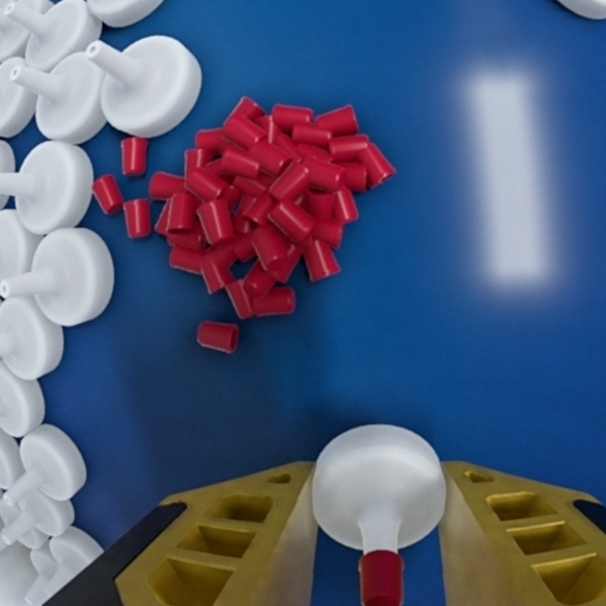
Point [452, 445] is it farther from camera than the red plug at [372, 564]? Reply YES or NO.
YES.
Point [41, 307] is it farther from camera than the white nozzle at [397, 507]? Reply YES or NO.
YES.
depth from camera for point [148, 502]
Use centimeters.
The z-distance from the camera to point [148, 502] is 13.6 cm.
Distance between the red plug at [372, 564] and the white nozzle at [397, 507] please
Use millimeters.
A string stretched from the red plug at [372, 564] to the white nozzle at [397, 507] would measure 19 mm.
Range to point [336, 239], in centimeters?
In camera coordinates, point [336, 239] has a depth of 10.1 cm.
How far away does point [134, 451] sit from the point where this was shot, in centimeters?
From where the picture was taken, point [134, 451] is about 13.2 cm away.
